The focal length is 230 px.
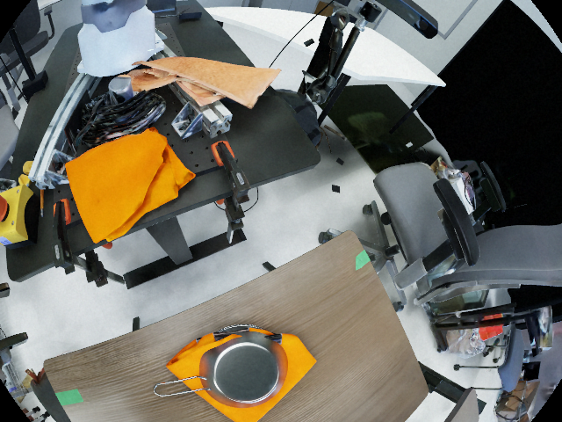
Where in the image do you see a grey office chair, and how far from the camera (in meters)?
(418, 221), 0.763 meters

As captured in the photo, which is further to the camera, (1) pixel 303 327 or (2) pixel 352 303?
(2) pixel 352 303

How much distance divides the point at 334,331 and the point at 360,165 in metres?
1.361

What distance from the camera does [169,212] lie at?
0.284m

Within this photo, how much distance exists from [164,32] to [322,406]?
94.4cm

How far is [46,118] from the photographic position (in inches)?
10.25

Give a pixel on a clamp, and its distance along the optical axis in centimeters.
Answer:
(93, 266), 25.8 centimeters

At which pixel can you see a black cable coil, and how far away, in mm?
[98, 106], 232 mm

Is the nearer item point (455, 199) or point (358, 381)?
point (358, 381)

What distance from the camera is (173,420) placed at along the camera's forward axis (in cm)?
19.9

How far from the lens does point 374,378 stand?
0.309 m

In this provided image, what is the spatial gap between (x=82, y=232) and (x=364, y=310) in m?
0.472

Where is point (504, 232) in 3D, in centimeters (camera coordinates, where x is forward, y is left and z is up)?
(61.0, -93.9, -9.0)

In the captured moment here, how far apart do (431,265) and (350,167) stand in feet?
3.293

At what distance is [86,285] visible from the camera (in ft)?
2.415

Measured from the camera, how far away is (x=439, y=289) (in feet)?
1.946

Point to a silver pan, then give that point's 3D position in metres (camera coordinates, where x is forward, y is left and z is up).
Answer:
(226, 380), at (0.227, 0.069, -0.217)

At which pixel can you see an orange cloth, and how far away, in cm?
[149, 162], 26.7 cm

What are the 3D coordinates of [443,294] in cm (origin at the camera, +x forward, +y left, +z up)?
(78.1, -73.3, -37.3)

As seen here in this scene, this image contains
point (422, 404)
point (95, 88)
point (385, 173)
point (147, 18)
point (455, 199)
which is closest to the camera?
point (147, 18)

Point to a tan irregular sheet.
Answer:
[212,76]

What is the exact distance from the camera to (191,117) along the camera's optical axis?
1.026ft

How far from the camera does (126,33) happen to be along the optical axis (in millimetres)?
224
